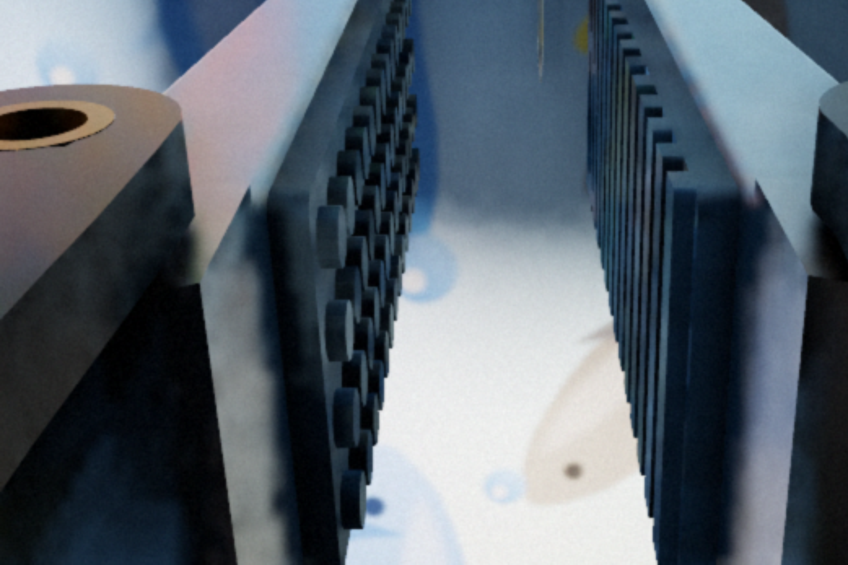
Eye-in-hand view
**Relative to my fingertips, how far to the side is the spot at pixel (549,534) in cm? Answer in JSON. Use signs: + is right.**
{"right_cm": 0.7}

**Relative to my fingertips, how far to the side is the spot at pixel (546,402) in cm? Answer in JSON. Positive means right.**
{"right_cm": 0.6}

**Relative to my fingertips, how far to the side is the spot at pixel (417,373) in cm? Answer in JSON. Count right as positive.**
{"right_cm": -1.2}

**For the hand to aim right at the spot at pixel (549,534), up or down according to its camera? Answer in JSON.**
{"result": "down"}

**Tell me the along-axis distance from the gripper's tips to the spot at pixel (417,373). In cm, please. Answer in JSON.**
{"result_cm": 4.3}

